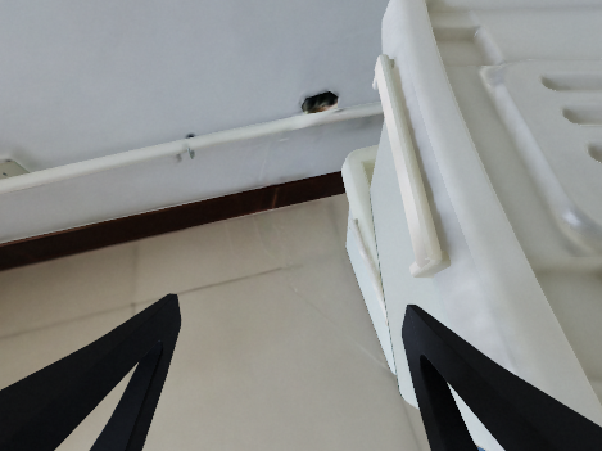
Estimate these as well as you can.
* **the white storage box at (420,251) forward distance from tips along the gripper's axis:** 1.9 inches
* **up/down move to align with point (574,332) (tool frame):** down by 1.3 inches
* **point (550,156) distance from fingertips:** 6.9 inches
* **sideways move to the white storage box at (420,251):** right by 2.5 inches
* **point (596,210) fingertip range:** 6.6 inches
* **point (574,332) left-right relation to gripper:** right
